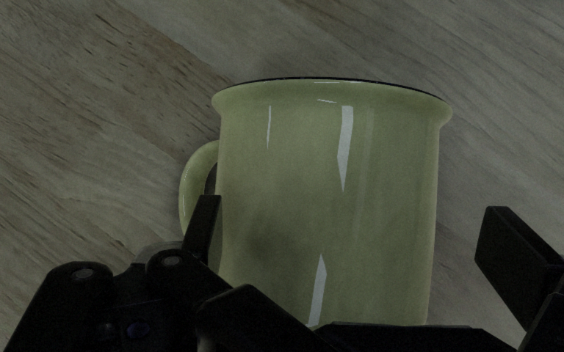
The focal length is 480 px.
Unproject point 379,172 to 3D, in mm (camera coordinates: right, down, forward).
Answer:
(31, -1, 155)

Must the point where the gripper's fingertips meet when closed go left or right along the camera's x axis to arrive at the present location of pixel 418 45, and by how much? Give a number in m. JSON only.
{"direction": "right", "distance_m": 0.048}

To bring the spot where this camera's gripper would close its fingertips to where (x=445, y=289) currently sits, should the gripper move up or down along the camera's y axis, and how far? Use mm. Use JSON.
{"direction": "down", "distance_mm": 43}

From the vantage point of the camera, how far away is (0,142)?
0.256 m

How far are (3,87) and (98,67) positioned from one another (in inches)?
2.07

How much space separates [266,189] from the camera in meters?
0.158

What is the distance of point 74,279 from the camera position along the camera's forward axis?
0.103m

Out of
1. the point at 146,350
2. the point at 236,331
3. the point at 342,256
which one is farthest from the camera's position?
the point at 342,256

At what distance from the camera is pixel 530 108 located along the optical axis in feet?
0.800

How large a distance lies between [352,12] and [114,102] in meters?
0.135

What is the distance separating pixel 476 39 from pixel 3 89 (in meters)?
0.253

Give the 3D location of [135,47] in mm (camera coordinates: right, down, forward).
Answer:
(-79, -70, 260)

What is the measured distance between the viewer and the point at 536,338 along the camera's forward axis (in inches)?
3.35

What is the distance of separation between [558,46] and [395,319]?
17.9 cm

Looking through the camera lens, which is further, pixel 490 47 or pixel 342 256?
pixel 490 47

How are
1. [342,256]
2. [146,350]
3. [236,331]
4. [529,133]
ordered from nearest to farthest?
[236,331]
[146,350]
[342,256]
[529,133]

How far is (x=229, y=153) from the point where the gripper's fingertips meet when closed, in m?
0.046

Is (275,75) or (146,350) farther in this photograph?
(275,75)

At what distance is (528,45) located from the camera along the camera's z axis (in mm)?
249

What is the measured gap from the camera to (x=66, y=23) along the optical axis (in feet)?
0.866

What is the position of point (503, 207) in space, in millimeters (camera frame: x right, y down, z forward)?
(71, 10, 154)

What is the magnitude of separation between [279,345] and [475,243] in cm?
18.1

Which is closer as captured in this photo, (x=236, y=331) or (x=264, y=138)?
(x=236, y=331)

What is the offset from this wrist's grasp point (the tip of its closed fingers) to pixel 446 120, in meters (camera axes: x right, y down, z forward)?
(0.040, -0.033, 0.014)

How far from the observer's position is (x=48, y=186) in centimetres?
25.1

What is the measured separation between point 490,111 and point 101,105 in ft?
0.662

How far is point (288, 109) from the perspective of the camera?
158 mm
